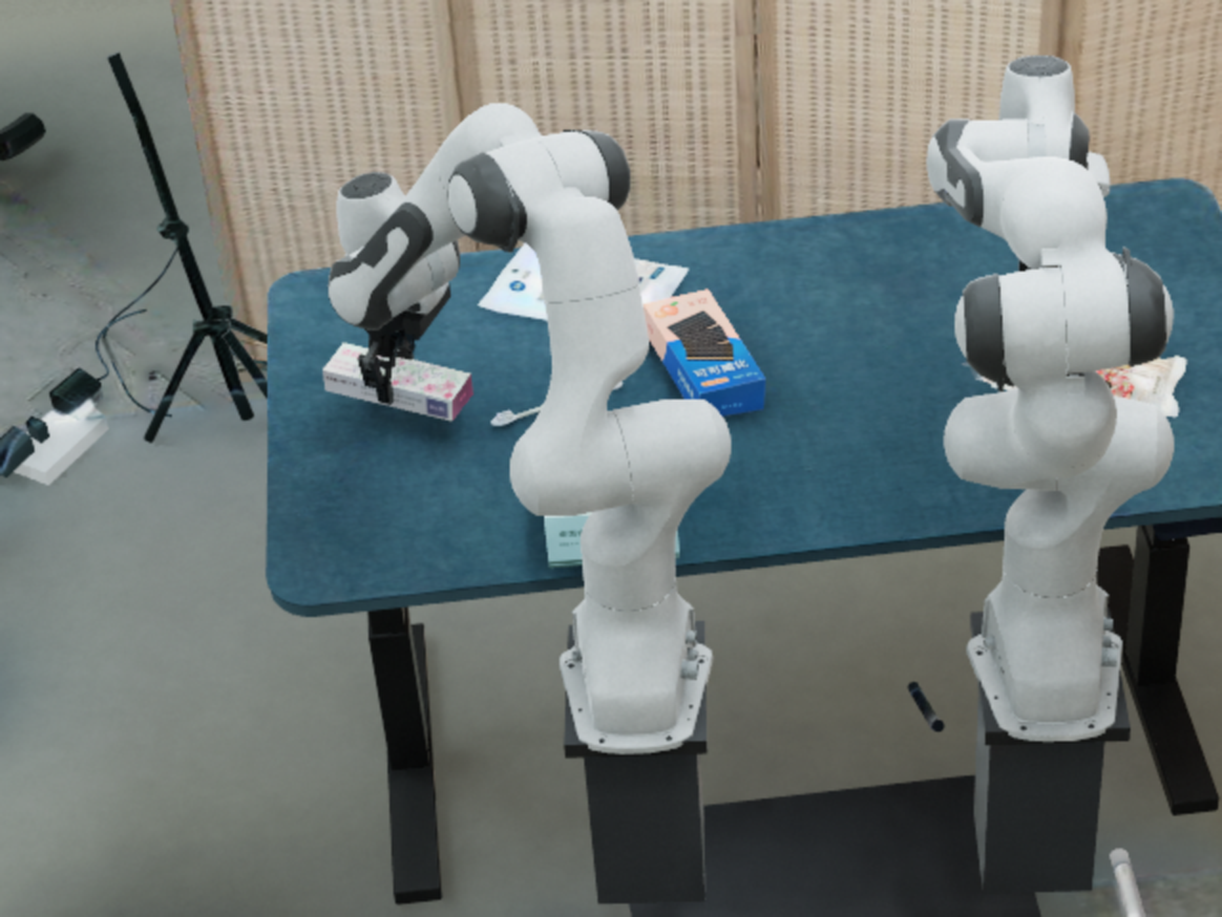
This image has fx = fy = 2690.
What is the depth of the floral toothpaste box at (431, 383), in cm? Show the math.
Real span ≈ 7.2 cm
Endpoints: (424, 414), (436, 365)
Apparent span = sqrt((436 - 424)^2 + (414 - 365)^2) = 50 px
Distance = focal length * real span / apparent span = 2690 * 7.2 / 50 = 387.4 cm
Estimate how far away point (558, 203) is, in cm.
303.9
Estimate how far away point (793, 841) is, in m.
3.834
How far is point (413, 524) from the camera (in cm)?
355.4
